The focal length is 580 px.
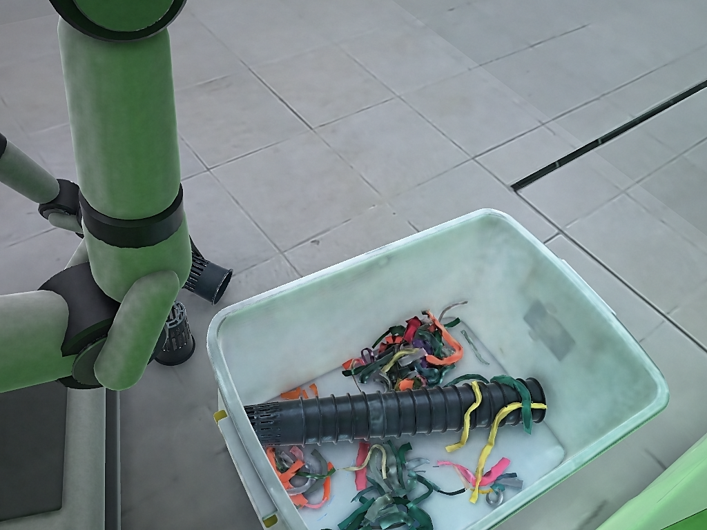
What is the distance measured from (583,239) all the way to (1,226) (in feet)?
4.22

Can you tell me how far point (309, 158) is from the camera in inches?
57.09

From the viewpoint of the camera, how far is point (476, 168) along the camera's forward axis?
1516 millimetres

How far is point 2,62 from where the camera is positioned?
151.8cm

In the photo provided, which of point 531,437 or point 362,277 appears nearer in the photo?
point 362,277

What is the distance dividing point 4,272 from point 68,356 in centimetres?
85.1

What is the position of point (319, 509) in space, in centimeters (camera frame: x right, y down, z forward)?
(-5.3, 37.8, 90.2)

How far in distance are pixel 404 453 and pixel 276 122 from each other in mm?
920

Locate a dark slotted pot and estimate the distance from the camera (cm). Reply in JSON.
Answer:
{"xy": [209, 288], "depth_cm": 107.5}

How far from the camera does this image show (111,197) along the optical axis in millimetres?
344

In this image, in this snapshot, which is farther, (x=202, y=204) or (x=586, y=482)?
(x=202, y=204)

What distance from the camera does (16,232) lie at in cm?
118.6

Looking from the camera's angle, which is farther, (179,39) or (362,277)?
(179,39)

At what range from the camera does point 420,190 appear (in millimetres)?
1434

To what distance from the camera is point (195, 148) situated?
1416 millimetres

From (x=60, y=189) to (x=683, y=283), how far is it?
1328mm

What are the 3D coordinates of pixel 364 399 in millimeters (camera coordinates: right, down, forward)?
(17, 219, 950)

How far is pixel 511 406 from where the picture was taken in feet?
3.21
